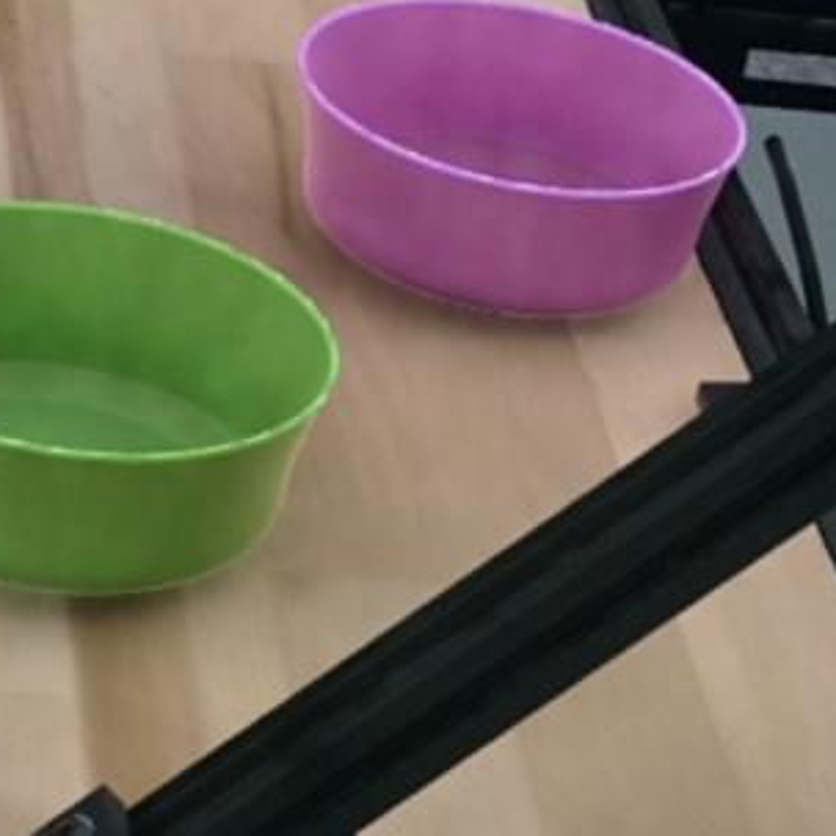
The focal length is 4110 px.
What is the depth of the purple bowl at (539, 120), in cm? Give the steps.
True size ≈ 10.6 cm
Opposite edges: (303, 107), (708, 208)
Size in the image = √((708 − 303)² + (208 − 107)²) = 417 px
Depth = focal length × true size / size in the image = 4110 × 10.6 / 417 = 104.5 cm
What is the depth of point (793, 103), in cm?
160.7
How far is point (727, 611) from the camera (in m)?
0.937
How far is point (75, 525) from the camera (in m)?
0.869
